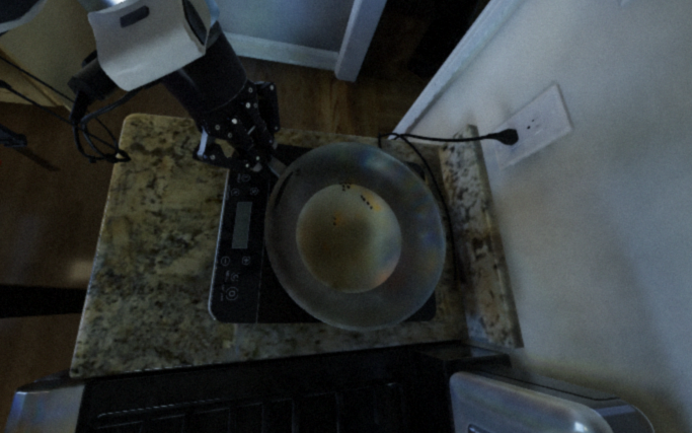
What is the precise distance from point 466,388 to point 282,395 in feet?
0.860

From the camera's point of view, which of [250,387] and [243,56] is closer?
[250,387]

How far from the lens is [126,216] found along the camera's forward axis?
0.418 meters

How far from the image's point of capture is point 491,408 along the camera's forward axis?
0.297 metres

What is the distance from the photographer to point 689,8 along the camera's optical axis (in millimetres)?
276

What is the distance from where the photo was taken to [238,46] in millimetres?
1564

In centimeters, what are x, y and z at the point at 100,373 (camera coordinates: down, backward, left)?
(21.7, -35.8, 34.0)

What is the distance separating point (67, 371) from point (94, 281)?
0.155 metres

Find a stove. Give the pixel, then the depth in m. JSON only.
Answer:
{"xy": [258, 400], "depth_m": 0.390}

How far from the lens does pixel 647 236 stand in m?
0.300

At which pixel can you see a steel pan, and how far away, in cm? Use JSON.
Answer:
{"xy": [384, 223], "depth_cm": 44.5}

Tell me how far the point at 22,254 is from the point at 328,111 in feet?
5.232

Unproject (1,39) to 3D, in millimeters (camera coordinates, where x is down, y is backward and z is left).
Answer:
(-615, -893, 1197)

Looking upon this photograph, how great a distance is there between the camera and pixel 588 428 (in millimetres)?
222

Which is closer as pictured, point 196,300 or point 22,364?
point 196,300

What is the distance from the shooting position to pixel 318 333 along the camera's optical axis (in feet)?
1.470

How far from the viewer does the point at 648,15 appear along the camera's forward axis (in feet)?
1.000

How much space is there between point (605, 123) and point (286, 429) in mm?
618

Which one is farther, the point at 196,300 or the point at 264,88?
the point at 196,300
